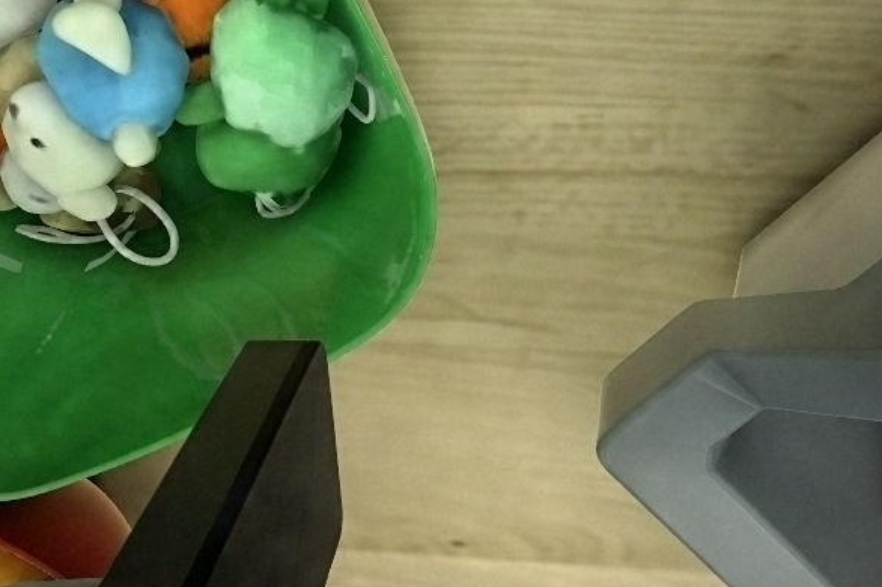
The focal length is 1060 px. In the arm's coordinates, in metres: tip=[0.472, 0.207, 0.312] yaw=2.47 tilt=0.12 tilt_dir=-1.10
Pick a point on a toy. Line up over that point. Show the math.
Toy: at (69, 136)
Where the gripper would land: (687, 22)
Offset right in the picture ~ -0.168 m
Offset up in the picture ~ -0.025 m
Picture right, in the arm's axes = (cos(yaw), sin(yaw)) = (cos(2.47), sin(2.47)) = (-0.783, 0.622)
Picture up, in the arm's axes = (-sin(yaw), cos(yaw)) = (-0.622, -0.783)
Move = offset right * picture right + offset up * picture up = -0.168 * (-0.783, 0.622) + (-0.025) * (-0.622, -0.783) = (0.147, -0.085) m
Target = tip + move = (0.472, 0.207) + (0.147, -0.085) = (0.619, 0.122) m
Distance to move = sqrt(0.147**2 + (-0.085)**2) = 0.170 m
Lined up already (within 0.02 m)? 0.170 >= 0.02, so no
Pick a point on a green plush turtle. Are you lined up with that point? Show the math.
Green plush turtle: at (261, 47)
Where the gripper would land: (687, 22)
Offset right in the picture ~ -0.115 m
Offset up in the picture ~ 0.000 m
Picture right, in the arm's axes = (cos(yaw), sin(yaw)) = (cos(2.47), sin(2.47)) = (-0.783, 0.622)
Picture up, in the arm's axes = (-sin(yaw), cos(yaw)) = (-0.622, -0.783)
Move = offset right * picture right + offset up * picture up = -0.115 * (-0.783, 0.622) + 0.000 * (-0.622, -0.783) = (0.090, -0.072) m
Target = tip + move = (0.472, 0.207) + (0.090, -0.072) = (0.562, 0.135) m
Distance to move = sqrt(0.090**2 + (-0.072)**2) = 0.115 m
Lined up (within 0.02 m)? 0.115 >= 0.02, so no
